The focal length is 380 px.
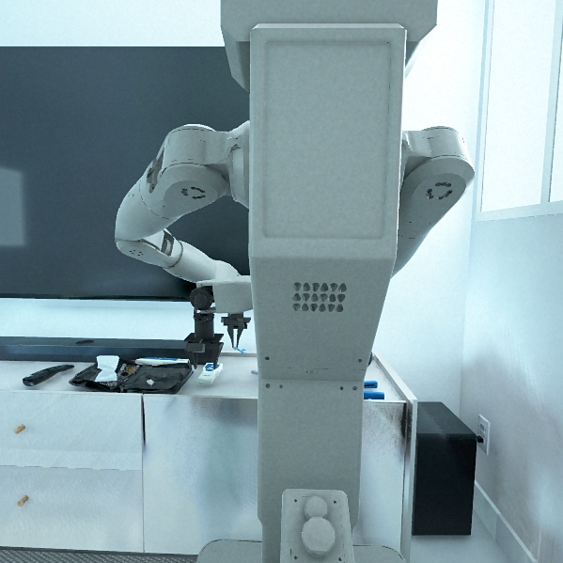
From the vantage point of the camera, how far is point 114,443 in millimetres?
1055

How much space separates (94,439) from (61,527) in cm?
28.0

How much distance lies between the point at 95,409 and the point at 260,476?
1.935 feet

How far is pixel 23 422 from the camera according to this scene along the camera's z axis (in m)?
1.057

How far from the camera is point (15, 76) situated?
4.747 ft

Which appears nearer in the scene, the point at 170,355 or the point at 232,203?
the point at 170,355

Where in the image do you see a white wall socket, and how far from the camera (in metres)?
(484,430), 1.423 metres

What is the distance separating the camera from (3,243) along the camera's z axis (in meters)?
1.518

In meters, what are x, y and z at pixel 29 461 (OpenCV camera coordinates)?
(-0.697, 0.499, 1.067)

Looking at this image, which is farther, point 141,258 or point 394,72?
point 141,258

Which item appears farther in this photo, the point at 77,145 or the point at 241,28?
the point at 77,145

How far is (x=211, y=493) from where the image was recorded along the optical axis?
106.3 centimetres

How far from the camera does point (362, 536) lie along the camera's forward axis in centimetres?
106.3

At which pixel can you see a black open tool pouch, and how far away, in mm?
[165,379], 1185 mm

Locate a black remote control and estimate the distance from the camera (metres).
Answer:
(39, 374), 1.142 metres

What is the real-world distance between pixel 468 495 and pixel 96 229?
5.443ft

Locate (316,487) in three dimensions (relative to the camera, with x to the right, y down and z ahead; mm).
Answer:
(62, 365, 688)

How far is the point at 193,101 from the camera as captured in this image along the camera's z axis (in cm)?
144.0

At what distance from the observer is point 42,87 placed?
1.449m

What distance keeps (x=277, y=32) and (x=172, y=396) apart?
35.21 inches
